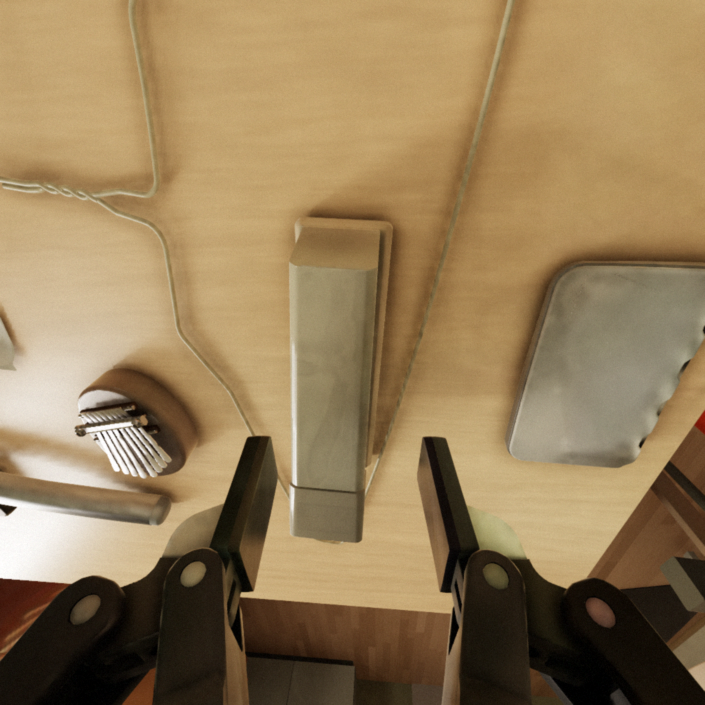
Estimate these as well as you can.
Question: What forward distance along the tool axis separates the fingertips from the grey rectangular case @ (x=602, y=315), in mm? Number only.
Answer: 42

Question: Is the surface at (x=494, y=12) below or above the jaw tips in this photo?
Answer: above

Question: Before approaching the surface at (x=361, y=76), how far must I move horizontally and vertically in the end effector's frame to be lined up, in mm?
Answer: 5 to the right, 111 up

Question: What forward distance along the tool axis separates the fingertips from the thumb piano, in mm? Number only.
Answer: 44

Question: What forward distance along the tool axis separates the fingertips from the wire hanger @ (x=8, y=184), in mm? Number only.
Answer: 65

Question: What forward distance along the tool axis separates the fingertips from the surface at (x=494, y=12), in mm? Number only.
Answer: 55

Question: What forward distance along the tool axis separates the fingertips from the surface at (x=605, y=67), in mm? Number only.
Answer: 53

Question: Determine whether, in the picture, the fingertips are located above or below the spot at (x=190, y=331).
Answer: below

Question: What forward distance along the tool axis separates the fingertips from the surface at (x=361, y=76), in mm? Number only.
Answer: 59

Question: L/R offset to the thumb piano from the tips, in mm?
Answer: 106 to the left

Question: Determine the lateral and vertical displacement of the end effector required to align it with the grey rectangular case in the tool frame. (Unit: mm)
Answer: 105 to the right, 32 up

